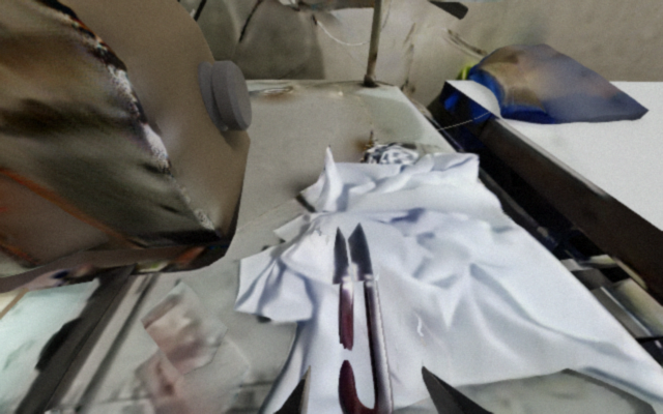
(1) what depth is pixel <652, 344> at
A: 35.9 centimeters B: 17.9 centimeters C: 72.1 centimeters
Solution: C: 72.1 centimeters
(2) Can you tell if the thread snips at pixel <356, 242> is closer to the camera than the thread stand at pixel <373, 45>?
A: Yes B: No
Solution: A: Yes
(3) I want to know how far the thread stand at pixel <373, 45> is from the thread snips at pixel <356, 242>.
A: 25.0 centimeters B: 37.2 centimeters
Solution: B: 37.2 centimeters
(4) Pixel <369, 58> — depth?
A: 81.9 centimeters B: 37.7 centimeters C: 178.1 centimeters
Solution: B: 37.7 centimeters
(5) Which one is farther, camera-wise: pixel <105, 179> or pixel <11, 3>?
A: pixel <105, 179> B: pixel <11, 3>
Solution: A: pixel <105, 179>
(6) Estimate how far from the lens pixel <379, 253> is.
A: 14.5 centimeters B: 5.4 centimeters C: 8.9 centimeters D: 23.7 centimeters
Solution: A: 14.5 centimeters
